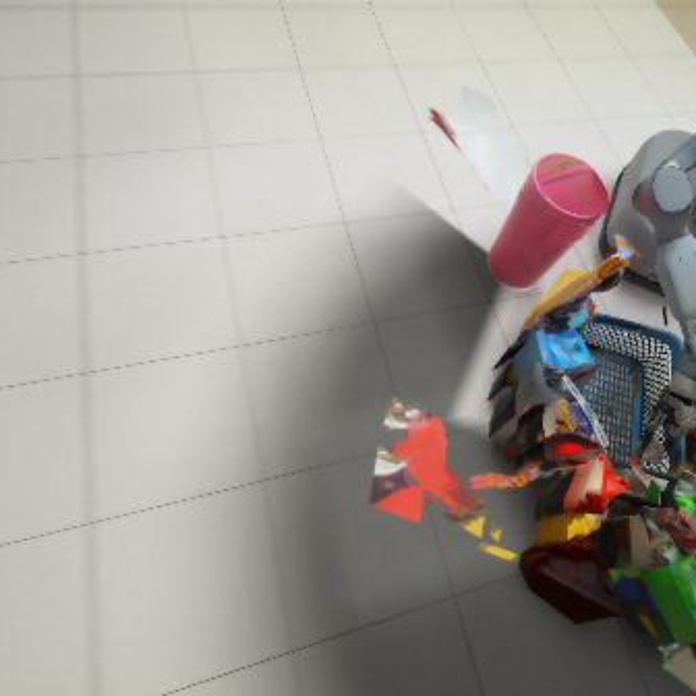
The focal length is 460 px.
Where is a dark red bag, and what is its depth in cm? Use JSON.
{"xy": [581, 568], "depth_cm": 112.0}
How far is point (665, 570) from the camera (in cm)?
100.4
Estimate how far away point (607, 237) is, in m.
1.586
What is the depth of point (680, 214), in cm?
98.8
